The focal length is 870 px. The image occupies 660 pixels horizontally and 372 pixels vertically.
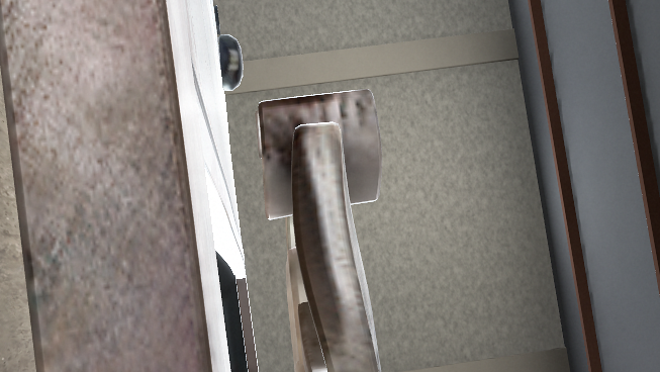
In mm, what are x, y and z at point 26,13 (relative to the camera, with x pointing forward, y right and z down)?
(239, -84, -48)

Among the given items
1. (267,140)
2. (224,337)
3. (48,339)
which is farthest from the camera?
(224,337)

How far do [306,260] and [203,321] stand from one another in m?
0.085

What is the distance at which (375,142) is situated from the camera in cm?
18.4

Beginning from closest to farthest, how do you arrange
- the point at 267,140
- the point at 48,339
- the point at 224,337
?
the point at 267,140, the point at 48,339, the point at 224,337

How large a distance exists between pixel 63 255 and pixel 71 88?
0.046m

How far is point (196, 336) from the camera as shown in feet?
0.766

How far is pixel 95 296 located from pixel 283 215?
0.071 meters

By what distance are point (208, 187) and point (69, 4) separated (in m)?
0.376

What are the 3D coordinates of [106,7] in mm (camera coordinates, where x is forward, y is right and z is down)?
(241, -62, -50)

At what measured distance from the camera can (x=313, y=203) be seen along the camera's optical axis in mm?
164

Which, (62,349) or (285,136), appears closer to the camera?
(285,136)

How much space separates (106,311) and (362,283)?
95 mm

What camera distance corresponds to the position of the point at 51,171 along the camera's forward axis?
235 millimetres

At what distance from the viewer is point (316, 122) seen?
18.1 centimetres

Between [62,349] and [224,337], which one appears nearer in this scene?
[62,349]

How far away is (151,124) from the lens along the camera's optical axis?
0.238 m

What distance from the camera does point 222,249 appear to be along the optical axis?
143.7 centimetres

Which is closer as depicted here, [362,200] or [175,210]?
[362,200]

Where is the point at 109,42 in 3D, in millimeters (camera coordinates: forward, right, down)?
(240, -61, -40)

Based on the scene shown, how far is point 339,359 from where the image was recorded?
0.501ft

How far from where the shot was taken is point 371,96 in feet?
0.601

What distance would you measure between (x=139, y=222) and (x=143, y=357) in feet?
0.119
